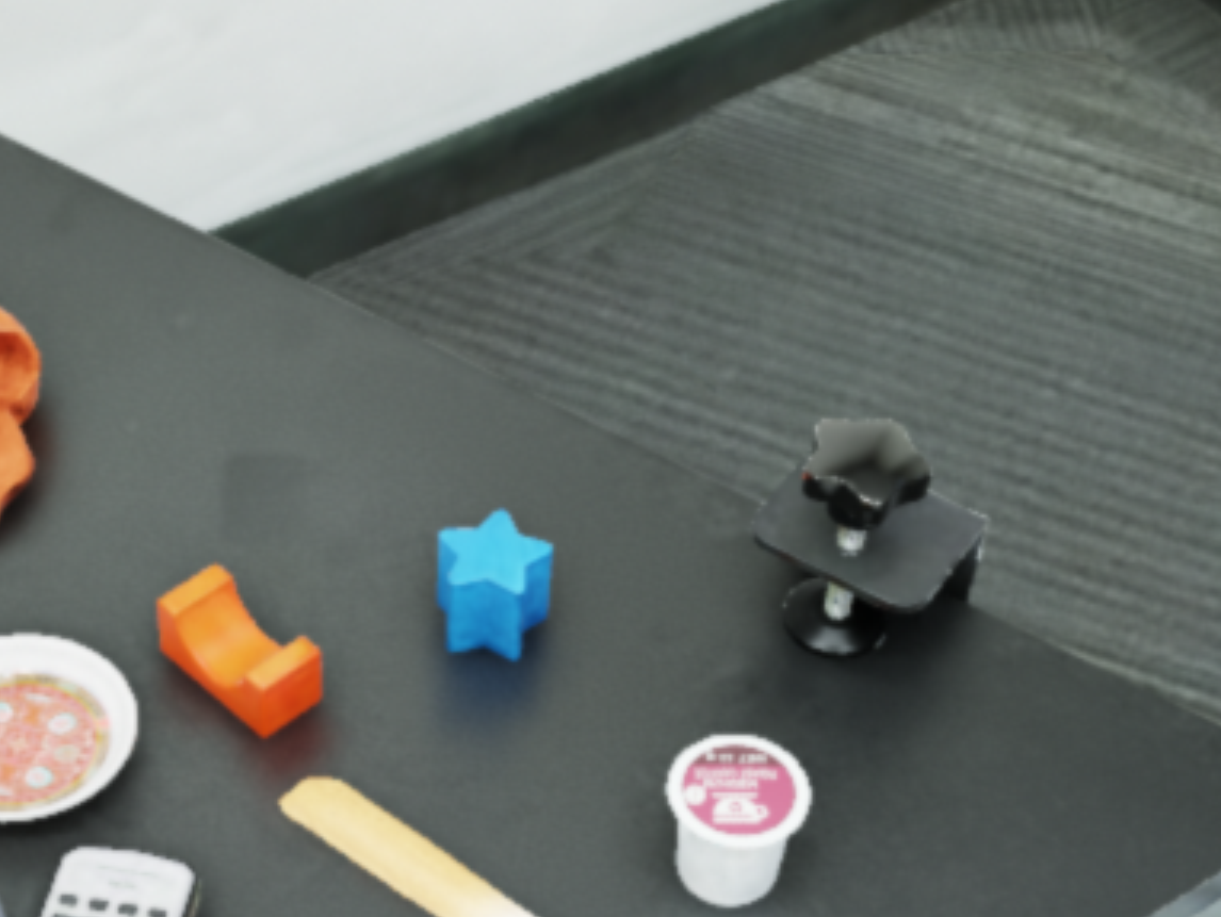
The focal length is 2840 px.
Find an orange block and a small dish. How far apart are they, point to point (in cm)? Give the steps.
Orange block: pixel (193, 621), depth ≈ 106.5 cm
Small dish: pixel (36, 726), depth ≈ 104.6 cm
Offset in the image plane ≈ 6.6 cm
Depth offset = 106.5 - 104.6 = 1.9 cm
Total distance = √(offset in the image plane² + depth offset²) = √(6.6² + 1.9²) = 6.9 cm
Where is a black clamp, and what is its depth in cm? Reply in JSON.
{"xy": [829, 500], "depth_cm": 105.7}
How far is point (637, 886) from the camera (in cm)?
103.0
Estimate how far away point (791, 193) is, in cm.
259.5
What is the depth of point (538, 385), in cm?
239.3
